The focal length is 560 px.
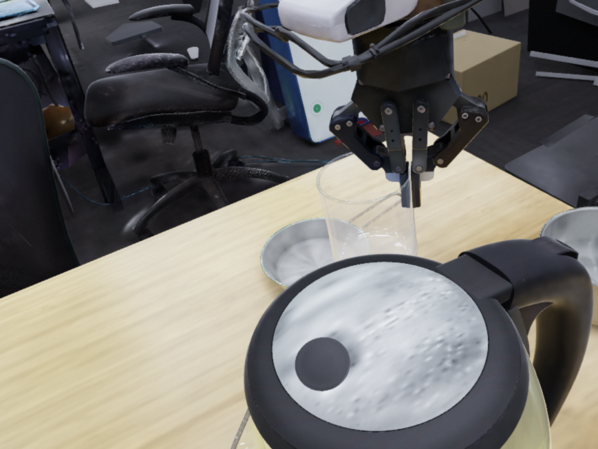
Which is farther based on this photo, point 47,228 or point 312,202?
point 47,228

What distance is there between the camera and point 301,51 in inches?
88.14

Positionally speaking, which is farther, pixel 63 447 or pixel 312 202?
pixel 312 202

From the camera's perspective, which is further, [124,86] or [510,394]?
[124,86]

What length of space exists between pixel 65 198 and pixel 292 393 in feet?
7.010

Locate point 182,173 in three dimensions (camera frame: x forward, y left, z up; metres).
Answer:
(2.047, 0.431, 0.188)

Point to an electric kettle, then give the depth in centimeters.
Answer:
(362, 405), 21.6 centimeters

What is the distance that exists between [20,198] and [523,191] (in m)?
0.803

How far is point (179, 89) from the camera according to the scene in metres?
1.746

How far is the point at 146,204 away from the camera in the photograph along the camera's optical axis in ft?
7.254

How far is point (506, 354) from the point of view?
227 mm

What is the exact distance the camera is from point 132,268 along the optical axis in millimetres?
683

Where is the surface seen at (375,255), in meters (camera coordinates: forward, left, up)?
(0.286, -0.039, -0.016)

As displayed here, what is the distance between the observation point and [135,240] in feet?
6.637

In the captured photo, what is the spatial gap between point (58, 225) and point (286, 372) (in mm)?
861

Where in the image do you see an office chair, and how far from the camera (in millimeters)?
[212, 94], 1728 millimeters

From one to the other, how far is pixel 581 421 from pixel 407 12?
1.120ft

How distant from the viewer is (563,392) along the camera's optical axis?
36.0cm

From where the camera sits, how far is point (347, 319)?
0.805 ft
